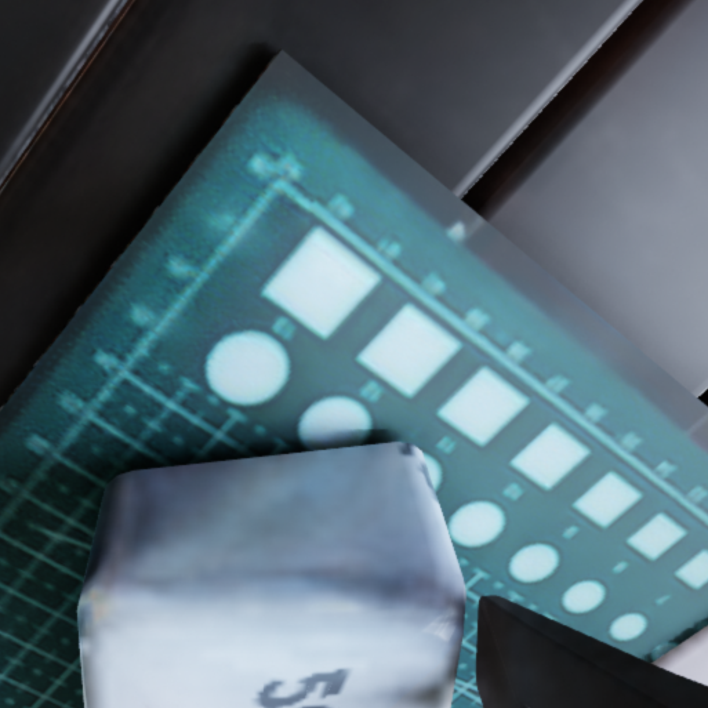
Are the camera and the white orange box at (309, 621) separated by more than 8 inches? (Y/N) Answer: N.
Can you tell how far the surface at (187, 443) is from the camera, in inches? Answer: 4.3
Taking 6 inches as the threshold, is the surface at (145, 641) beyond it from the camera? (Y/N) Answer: N.
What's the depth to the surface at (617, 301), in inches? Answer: 4.6
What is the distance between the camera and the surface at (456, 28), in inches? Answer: 3.5
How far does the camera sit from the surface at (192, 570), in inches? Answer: 3.6
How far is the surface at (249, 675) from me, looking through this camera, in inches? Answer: 3.7
